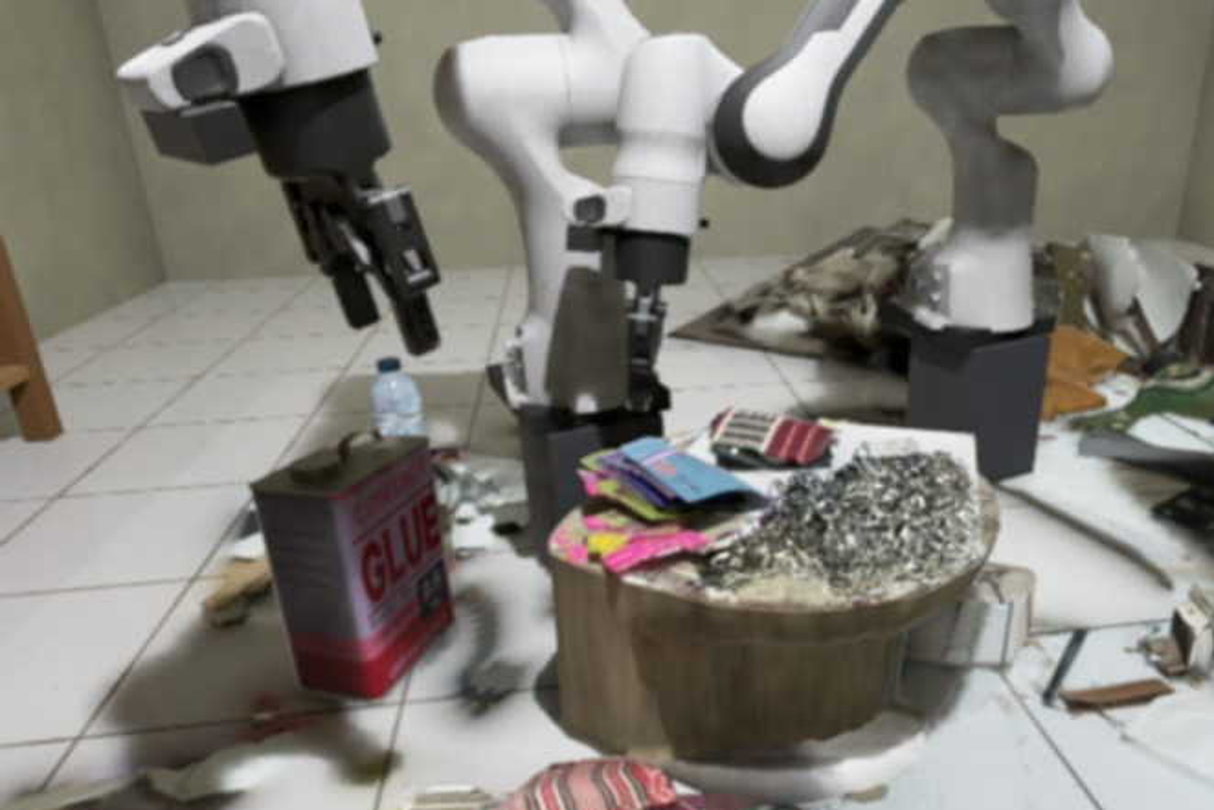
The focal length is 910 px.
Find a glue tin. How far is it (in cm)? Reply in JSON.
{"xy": [344, 550], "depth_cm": 84.8}
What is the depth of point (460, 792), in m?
0.789
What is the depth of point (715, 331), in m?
2.112
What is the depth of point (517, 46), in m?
0.898
